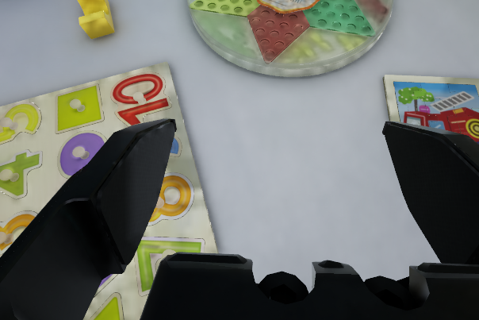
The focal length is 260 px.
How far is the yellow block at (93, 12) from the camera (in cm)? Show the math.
Actual size ≈ 3.4 cm
Edge pixels: (84, 14), (110, 9)
Size in pixels = sqrt((110 - 84)^2 + (14 - 9)^2) = 26 px
Depth = focal length * actual size / size in pixels = 260 * 3.4 / 26 = 34.0 cm
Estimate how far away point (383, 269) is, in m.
0.23
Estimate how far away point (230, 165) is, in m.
0.28
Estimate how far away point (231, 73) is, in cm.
32.2
